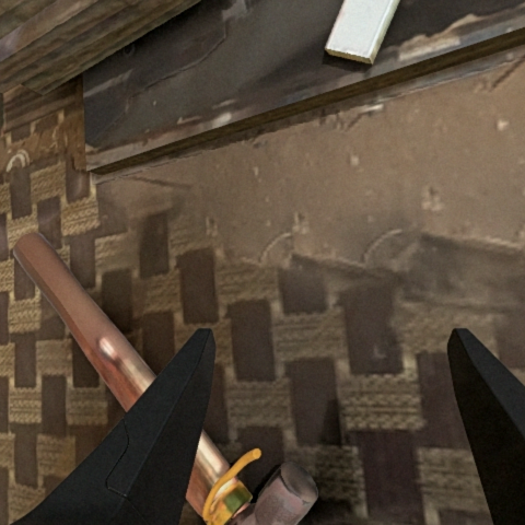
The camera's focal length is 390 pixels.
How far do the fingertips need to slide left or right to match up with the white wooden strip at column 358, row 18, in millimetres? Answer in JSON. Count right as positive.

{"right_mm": 18}

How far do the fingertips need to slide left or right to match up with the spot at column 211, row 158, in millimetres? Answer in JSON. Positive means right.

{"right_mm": -73}

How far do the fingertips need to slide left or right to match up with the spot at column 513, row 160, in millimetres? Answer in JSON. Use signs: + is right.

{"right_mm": 91}

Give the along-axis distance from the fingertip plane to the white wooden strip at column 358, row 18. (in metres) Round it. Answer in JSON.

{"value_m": 0.16}

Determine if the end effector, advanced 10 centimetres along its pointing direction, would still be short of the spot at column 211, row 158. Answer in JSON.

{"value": true}

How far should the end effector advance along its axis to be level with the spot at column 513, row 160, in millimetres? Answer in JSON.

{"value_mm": 97}

